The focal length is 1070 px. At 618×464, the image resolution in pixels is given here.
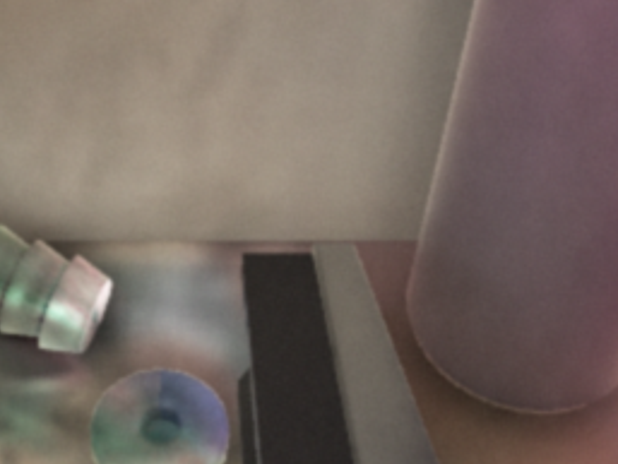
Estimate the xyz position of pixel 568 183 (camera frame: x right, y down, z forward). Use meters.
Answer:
(0.028, -0.005, 0.118)

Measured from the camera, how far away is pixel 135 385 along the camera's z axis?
0.461 ft

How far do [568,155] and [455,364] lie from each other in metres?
0.042

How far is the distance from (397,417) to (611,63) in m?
0.041

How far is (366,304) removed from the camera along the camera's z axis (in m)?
0.106

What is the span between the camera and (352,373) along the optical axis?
0.316 ft

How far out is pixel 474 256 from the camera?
0.134 meters

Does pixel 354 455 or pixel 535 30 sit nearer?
pixel 354 455

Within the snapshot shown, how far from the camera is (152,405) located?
139mm

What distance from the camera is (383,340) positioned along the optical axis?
101 mm

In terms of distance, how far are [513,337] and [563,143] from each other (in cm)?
3.2

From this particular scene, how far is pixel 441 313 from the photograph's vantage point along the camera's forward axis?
145 millimetres

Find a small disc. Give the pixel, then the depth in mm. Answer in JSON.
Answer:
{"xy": [150, 417], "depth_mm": 141}

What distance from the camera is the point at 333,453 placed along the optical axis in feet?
0.292

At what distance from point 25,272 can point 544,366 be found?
0.069 meters

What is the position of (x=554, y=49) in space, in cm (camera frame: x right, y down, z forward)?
(2.4, -1.8, 10.9)
